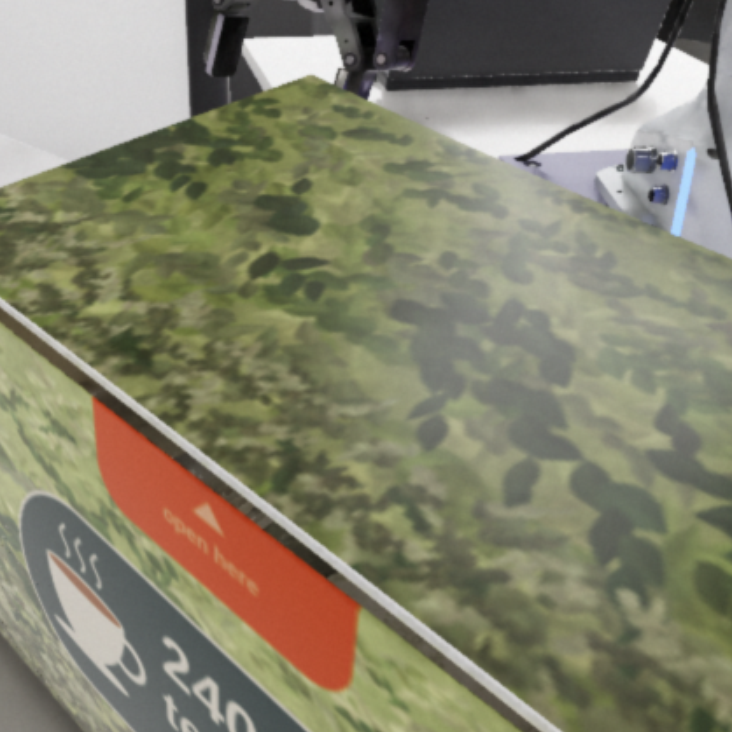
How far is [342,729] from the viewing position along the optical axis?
0.157m

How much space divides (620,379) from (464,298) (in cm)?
3.7

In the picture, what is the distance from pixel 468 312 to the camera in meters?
0.201

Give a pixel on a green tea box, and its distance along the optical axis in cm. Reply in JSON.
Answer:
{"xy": [330, 319], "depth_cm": 19.6}

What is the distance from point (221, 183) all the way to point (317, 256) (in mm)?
44

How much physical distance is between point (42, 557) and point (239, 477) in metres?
0.099

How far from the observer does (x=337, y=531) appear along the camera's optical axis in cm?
14.7

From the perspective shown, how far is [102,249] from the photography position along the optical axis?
217mm

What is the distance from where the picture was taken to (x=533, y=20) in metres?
1.185

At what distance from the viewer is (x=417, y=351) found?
18.9 centimetres

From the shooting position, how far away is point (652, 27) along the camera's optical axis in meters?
1.236

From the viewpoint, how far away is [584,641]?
13.3 cm

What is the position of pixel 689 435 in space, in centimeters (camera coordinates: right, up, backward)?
(5.3, -1.2, -17.3)

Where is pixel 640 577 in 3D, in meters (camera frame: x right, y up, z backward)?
(0.038, -0.030, -0.144)
